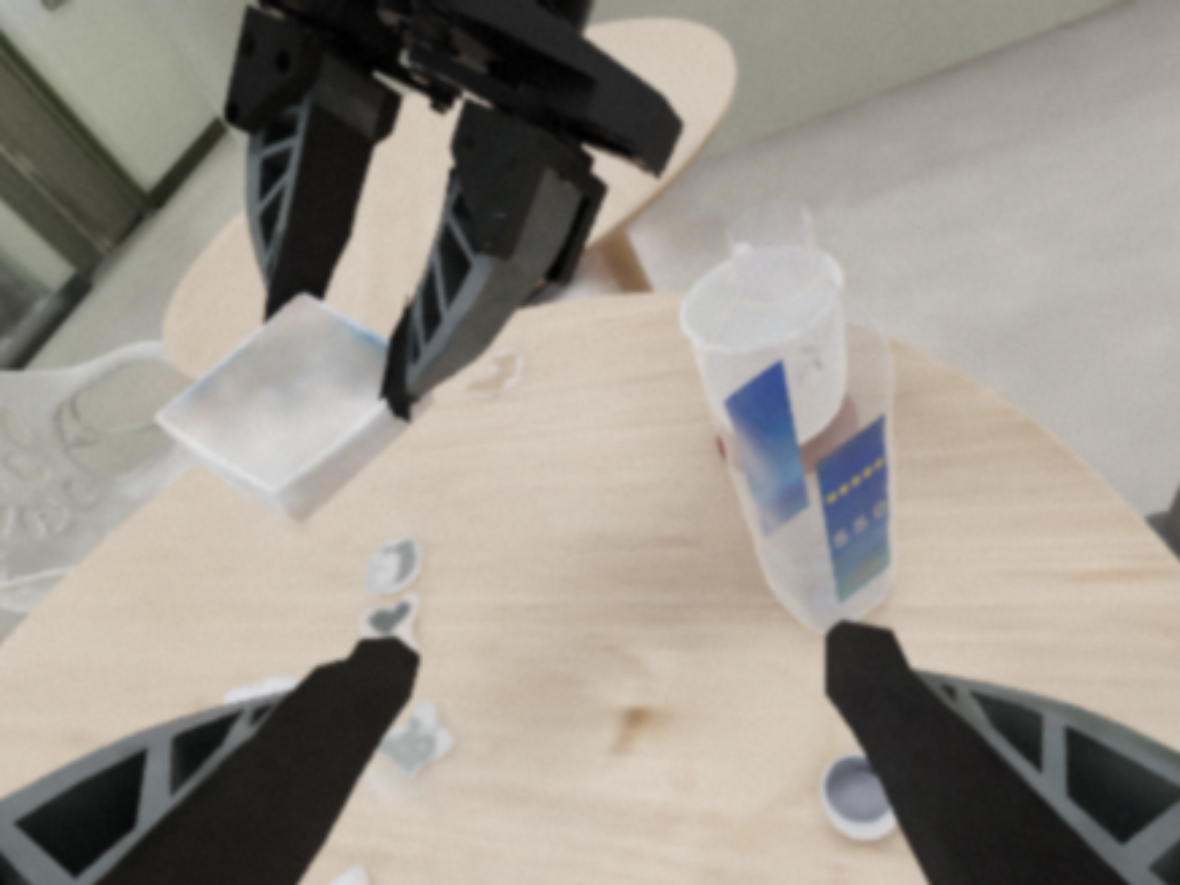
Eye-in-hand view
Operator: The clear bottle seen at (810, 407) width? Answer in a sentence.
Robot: The clear bottle seen at (810, 407) is approximately 2.7 inches in width.
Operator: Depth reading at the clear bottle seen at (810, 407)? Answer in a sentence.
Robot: The camera's distance to the clear bottle seen at (810, 407) comes out to 8.9 inches.
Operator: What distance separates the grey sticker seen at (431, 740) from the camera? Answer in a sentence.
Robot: From the viewpoint of this photo, the grey sticker seen at (431, 740) is 15.6 inches away.
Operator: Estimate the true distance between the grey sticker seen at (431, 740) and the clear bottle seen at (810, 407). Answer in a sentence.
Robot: From the grey sticker seen at (431, 740) to the clear bottle seen at (810, 407) it is 11.8 inches.
